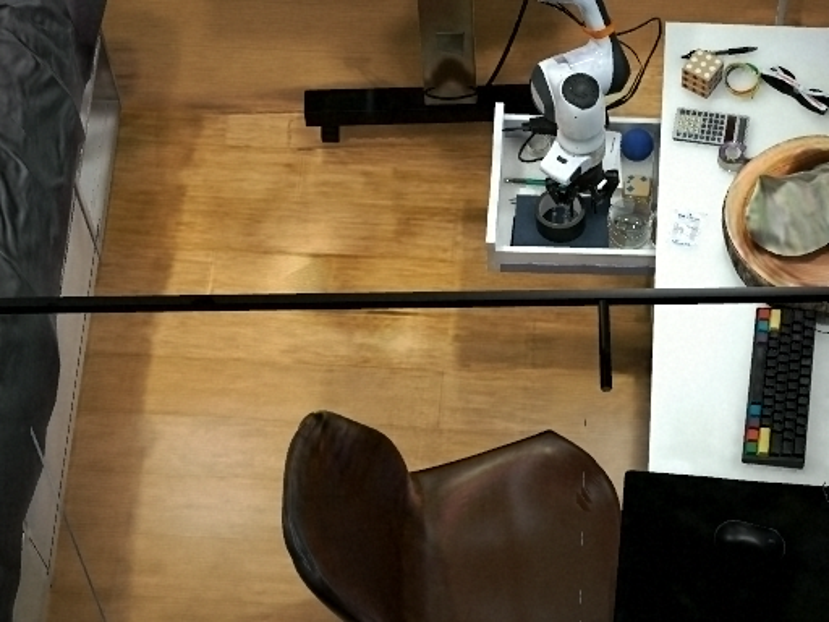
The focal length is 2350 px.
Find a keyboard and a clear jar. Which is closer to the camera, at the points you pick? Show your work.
Keyboard: pixel (768, 405), depth ≈ 392.6 cm
Clear jar: pixel (619, 237), depth ≈ 439.6 cm
Comparison: 392.6 < 439.6
Closer: keyboard
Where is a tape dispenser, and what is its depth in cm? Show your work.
Location: (726, 148)
Opposite edges: (720, 166), (744, 145)
Span in pixels = √((744 − 720)² + (166 − 145)²) = 32 px
Actual span ≈ 5.8 cm
Distance = focal length × actual span ÷ span in pixels = 2350 × 5.8 ÷ 32 = 425.9 cm
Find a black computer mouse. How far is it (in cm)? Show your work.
Location: (737, 532)
Opposite edges: (714, 533), (785, 551)
Span in pixels = √((785 − 714)² + (551 − 533)²) = 73 px
Actual span ≈ 11.8 cm
Distance = focal length × actual span ÷ span in pixels = 2350 × 11.8 ÷ 73 = 379.9 cm
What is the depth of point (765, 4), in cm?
534.7
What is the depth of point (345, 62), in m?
5.317
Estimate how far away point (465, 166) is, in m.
5.150
